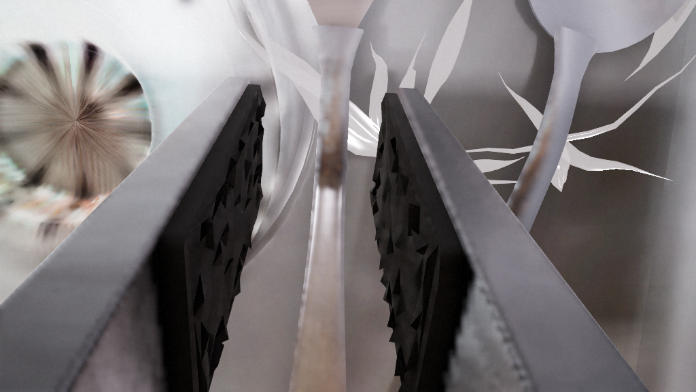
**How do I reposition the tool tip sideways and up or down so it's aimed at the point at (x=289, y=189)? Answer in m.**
The gripper is lined up with the point at (x=289, y=189) once it moves 0.008 m to the left and 0.018 m down.

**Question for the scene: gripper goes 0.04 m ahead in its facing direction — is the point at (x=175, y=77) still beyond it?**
no

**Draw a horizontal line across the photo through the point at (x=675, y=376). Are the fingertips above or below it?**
In the photo, the fingertips are above the point at (x=675, y=376).

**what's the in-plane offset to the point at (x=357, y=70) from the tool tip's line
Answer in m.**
In its own frame, the gripper should go toward the point at (x=357, y=70) by 0.008 m to the right and 0.007 m up.

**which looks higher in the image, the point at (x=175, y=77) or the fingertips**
The point at (x=175, y=77) is higher in the image.

